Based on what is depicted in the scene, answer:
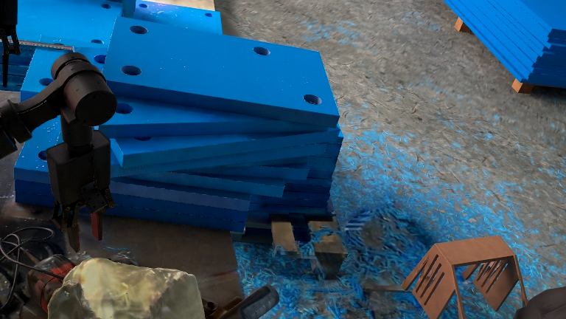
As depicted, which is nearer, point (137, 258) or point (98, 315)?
point (98, 315)

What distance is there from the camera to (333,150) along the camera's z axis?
2.415m

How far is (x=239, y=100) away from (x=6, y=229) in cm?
54.8

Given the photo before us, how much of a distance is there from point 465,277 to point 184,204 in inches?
62.38

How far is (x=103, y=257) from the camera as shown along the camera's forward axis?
132.1 centimetres

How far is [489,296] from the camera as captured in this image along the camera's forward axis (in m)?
2.505

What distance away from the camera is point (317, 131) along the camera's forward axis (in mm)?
1418

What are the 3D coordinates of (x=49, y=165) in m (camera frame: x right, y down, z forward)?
(-0.364, 0.010, 1.004)

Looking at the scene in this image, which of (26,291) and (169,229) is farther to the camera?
(169,229)

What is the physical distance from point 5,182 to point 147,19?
1.497m

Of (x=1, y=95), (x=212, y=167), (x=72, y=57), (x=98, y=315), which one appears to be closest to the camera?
(x=72, y=57)

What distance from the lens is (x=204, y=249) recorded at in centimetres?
140.7

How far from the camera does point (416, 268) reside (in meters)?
2.435

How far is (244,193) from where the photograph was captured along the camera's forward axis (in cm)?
144.4

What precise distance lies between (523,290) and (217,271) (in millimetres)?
1452

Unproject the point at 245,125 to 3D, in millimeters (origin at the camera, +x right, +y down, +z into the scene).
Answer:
(-77, -71, 1328)

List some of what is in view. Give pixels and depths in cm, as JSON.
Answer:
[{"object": "dark metal tube", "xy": [247, 311], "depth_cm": 123.5}, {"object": "large blue block", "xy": [238, 84], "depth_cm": 137.2}]

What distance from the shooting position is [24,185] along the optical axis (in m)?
1.360
